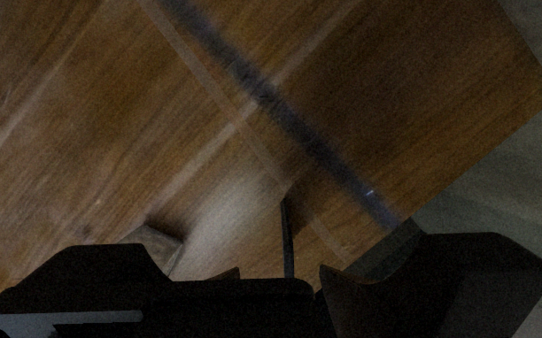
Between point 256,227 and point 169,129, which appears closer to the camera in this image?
point 169,129

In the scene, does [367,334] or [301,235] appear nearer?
[367,334]

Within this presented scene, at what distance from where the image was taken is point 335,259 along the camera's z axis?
244 millimetres

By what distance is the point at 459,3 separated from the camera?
188mm

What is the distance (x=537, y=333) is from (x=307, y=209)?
3.294 feet

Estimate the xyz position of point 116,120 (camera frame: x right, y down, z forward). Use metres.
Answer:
(-0.168, -0.053, 0.217)

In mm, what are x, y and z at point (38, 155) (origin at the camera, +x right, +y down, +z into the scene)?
(-263, -16, 227)

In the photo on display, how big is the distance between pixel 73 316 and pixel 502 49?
0.34 metres

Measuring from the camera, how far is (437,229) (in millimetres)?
910

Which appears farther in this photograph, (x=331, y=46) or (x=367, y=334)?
(x=331, y=46)

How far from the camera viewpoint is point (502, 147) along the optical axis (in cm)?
30.4

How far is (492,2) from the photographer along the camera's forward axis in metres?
0.19

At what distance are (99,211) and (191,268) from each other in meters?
0.13

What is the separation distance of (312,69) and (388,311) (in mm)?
204

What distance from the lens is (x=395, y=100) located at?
20.6 centimetres

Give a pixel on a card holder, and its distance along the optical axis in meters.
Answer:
[288, 247], 0.139 meters

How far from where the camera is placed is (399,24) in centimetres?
19.2

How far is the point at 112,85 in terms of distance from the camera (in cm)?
21.0
